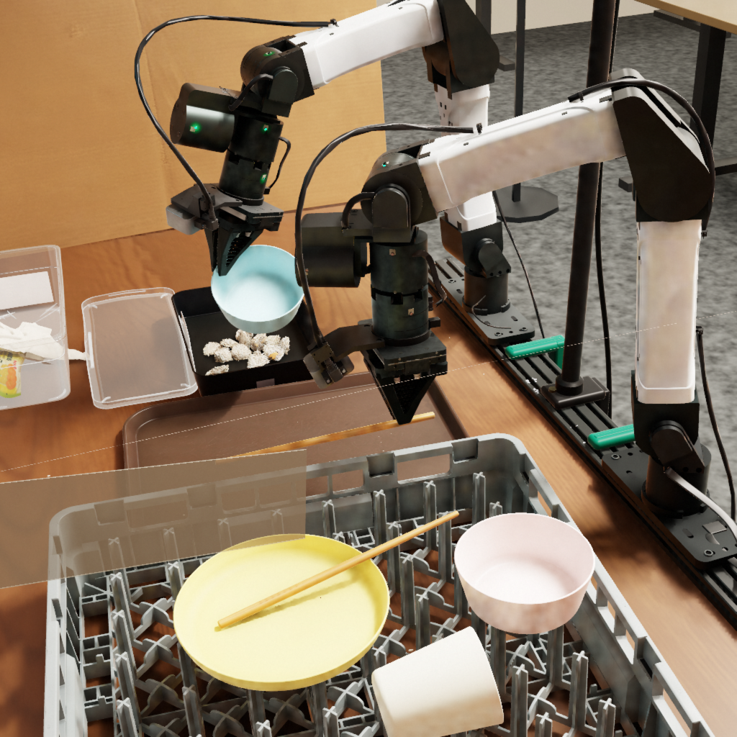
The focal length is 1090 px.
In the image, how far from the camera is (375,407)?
55.45 inches

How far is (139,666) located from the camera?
1036 millimetres

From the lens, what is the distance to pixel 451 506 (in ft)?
3.931

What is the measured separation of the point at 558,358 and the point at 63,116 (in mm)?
928

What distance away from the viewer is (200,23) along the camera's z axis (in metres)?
1.810

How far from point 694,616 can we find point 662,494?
13.2 centimetres

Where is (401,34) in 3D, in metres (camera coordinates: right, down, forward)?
(0.039, -0.402, 1.307)

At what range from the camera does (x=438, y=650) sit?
2.700ft

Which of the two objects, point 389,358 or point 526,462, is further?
point 526,462

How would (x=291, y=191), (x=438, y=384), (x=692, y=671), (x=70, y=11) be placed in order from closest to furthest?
(x=692, y=671) < (x=438, y=384) < (x=70, y=11) < (x=291, y=191)

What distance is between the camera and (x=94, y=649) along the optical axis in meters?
1.031

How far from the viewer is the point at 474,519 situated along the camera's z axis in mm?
1139

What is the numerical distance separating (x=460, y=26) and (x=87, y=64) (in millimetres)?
750

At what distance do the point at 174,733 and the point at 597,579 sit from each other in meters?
0.392

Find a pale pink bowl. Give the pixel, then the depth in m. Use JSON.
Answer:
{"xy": [491, 557], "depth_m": 0.985}

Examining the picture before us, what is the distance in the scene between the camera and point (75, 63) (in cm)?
178.0

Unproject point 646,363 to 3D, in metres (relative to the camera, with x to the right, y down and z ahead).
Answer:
(0.271, -0.005, 1.061)

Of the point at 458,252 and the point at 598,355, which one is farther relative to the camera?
the point at 598,355
